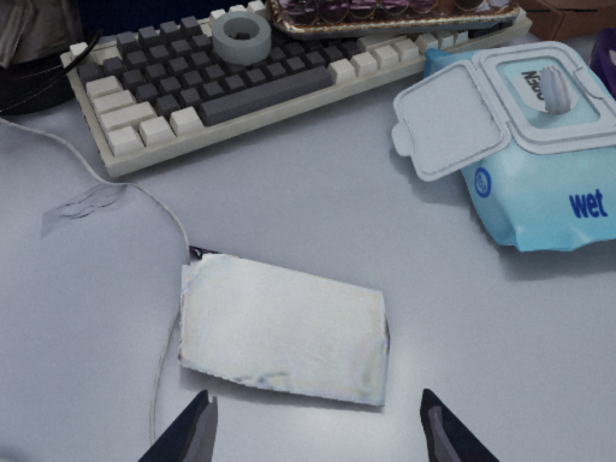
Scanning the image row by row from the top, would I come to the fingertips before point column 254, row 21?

No.

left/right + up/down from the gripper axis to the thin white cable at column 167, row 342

78mm left and 65mm down.

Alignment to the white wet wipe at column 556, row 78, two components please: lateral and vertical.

156mm right and 62mm up.

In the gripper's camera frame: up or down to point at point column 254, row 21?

Up.

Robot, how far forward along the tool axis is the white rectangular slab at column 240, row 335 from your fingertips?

98mm.

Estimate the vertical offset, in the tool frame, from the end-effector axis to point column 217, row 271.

40mm down.

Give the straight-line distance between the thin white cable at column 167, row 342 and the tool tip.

144mm.

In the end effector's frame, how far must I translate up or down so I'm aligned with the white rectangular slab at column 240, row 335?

57mm down.

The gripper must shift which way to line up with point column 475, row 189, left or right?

Right.

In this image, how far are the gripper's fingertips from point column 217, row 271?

150mm.

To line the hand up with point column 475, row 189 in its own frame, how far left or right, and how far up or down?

116mm right and 11mm down.

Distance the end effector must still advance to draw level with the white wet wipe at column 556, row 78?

201mm.

